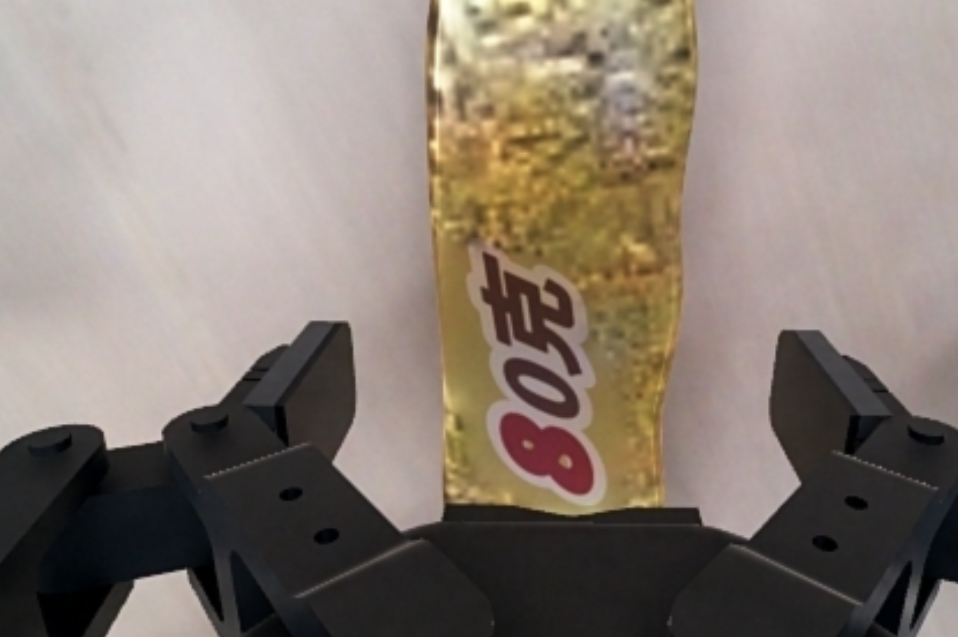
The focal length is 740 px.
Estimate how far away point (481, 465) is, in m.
0.19
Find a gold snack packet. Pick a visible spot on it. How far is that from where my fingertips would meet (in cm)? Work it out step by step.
Where the fingertips would meet: pixel (564, 357), depth: about 15.5 cm
Gold snack packet: pixel (548, 38), depth: about 15.2 cm
Ahead = object depth - fingertip depth = 15.2 - 15.5 = -0.3 cm
Right of the fingertips: about -0.3 cm
Down from the fingertips: about -6.6 cm
Distance = sqrt(ahead^2 + right^2 + down^2) = sqrt((-0.3)^2 + (-0.3)^2 + (-6.6)^2) = 6.6 cm
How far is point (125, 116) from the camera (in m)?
0.20
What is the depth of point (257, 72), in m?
0.19
